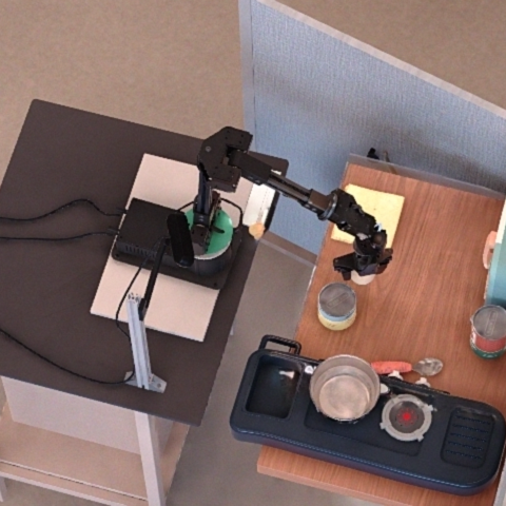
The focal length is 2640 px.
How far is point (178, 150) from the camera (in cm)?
469.7
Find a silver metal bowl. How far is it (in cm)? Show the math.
Pixel: (345, 381)
Edges: (320, 363), (368, 412)
Span in pixels = √((368 − 320)² + (412 − 363)²) = 69 px
True span ≈ 11.5 cm
Depth = focal length × true span ÷ span in pixels = 2640 × 11.5 ÷ 69 = 440.0 cm
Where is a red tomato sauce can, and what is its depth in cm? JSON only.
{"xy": [481, 349], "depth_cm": 445.9}
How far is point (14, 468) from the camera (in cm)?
503.3
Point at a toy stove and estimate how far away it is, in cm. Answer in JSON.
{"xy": [414, 428], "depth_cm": 438.8}
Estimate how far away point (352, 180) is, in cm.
464.8
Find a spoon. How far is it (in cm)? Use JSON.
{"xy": [435, 364], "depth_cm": 448.0}
